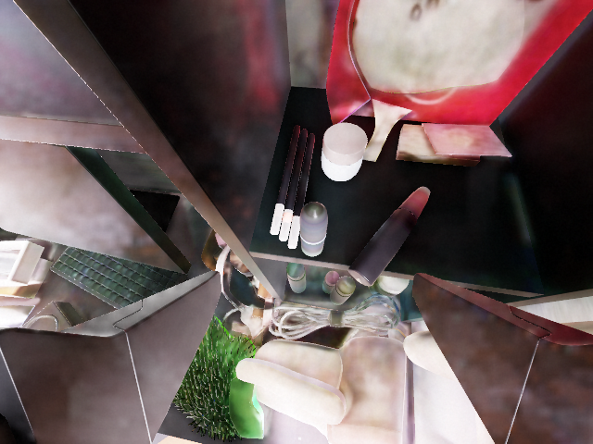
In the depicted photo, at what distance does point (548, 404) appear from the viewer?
0.174 feet

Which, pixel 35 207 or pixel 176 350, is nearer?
pixel 176 350

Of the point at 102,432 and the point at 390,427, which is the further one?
the point at 390,427

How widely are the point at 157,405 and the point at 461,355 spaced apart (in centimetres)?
9.3

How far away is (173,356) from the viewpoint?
0.246 ft

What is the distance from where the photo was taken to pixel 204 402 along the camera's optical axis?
40.9 cm

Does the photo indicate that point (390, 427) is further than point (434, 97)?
Yes

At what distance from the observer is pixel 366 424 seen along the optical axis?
335 millimetres

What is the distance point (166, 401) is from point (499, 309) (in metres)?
0.101

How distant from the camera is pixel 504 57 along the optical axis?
21.0 cm

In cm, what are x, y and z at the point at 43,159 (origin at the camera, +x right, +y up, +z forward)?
(-27.0, 6.7, 25.8)

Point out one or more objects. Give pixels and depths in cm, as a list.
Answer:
- white power cord (332, 315): 45.3 cm
- grey cylindrical tube (313, 247): 19.3 cm
- cream flared strip (381, 132): 25.0 cm

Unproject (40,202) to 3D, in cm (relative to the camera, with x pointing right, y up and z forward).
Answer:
(-37.7, 2.9, 35.6)

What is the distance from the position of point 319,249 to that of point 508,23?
231 mm

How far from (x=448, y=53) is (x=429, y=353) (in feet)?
1.016

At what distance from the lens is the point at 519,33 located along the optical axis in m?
0.194

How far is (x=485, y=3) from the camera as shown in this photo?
0.181 metres

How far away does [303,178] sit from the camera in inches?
9.63
